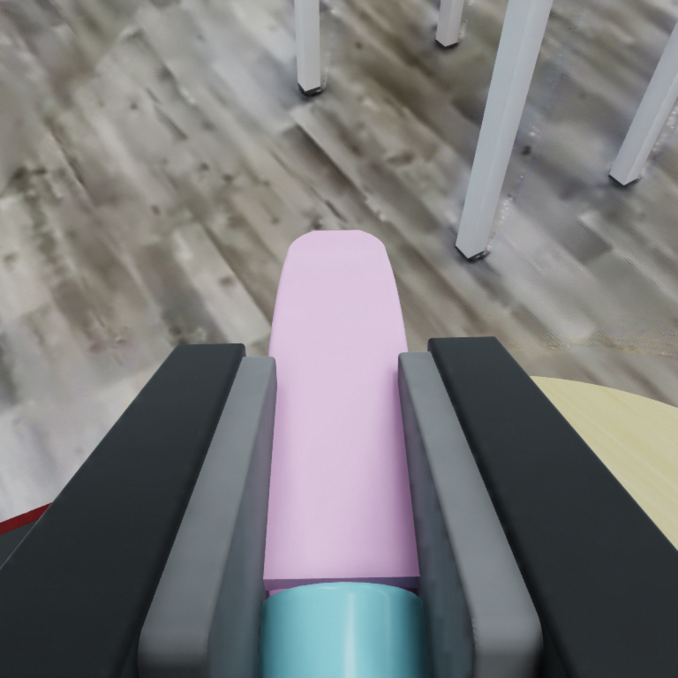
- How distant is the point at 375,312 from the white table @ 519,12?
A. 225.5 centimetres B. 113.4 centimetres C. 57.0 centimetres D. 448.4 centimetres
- B. 113.4 centimetres
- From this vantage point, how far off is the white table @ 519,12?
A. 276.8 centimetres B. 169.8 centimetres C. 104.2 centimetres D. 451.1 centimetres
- C. 104.2 centimetres
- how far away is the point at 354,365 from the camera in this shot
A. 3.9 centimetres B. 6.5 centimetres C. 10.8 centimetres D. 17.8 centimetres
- B. 6.5 centimetres
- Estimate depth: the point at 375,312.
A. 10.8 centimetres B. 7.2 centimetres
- B. 7.2 centimetres
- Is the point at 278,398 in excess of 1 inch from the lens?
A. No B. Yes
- B. Yes
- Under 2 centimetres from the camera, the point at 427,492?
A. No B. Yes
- A. No
